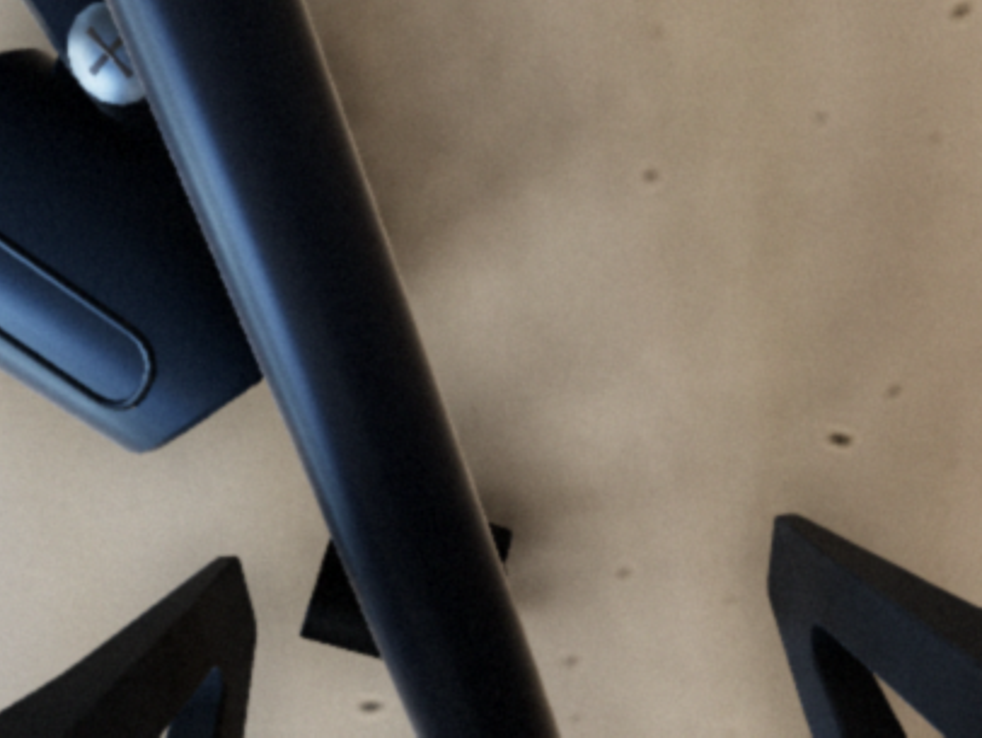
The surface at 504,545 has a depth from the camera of 0.12 m.
